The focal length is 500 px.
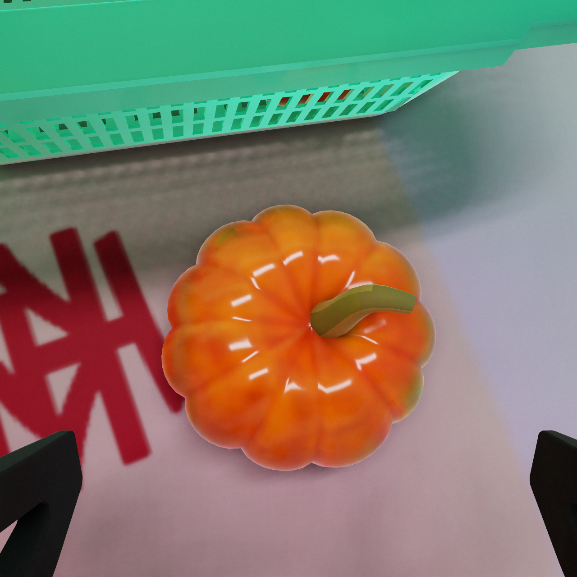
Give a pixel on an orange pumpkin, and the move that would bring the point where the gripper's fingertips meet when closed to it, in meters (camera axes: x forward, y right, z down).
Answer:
[300,291], offset (0.038, 0.000, -0.035)

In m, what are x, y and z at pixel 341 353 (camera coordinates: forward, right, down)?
(0.144, 0.015, 0.019)

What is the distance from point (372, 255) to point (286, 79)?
0.064m

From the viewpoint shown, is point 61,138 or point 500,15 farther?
point 61,138

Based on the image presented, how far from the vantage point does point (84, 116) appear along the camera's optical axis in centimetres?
15.6

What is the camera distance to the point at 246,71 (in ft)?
0.329

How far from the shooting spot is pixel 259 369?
5.39 inches

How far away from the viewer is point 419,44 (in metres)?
0.107

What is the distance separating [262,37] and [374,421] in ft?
0.334

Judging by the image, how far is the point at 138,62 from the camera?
0.317 ft

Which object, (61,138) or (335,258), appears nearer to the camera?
(335,258)

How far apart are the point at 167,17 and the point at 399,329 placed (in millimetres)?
98

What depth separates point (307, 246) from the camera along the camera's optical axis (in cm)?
14.8

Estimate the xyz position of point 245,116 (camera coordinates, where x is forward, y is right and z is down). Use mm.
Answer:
(185, -16, -63)

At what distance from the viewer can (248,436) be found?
0.143 meters

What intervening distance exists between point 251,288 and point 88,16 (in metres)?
0.075

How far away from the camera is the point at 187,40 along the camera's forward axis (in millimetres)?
99
